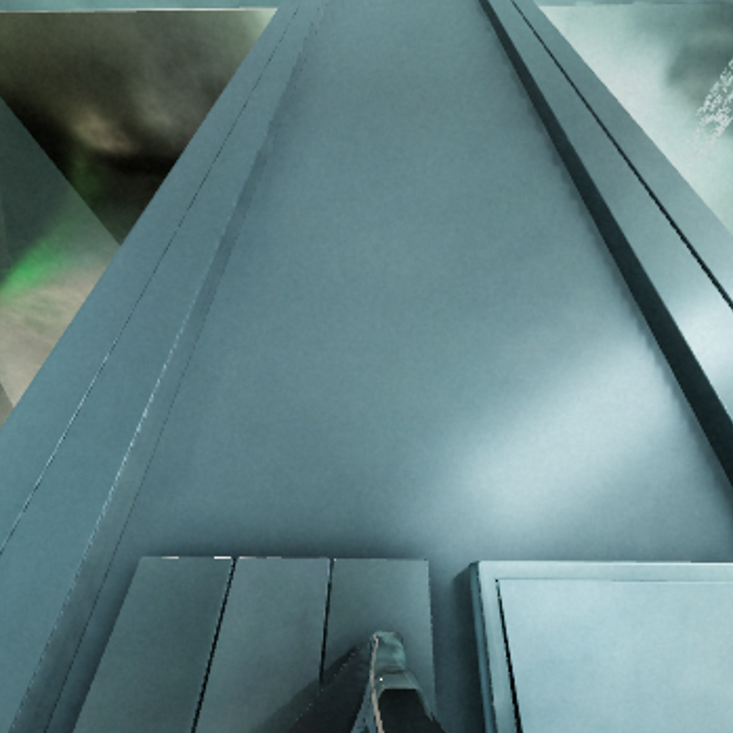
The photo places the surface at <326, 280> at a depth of 0.171m.
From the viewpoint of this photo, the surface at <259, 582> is 0.087m away.
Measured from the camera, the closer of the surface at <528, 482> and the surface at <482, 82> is the surface at <528, 482>.
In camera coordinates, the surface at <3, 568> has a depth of 0.093m.
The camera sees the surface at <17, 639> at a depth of 0.082m.
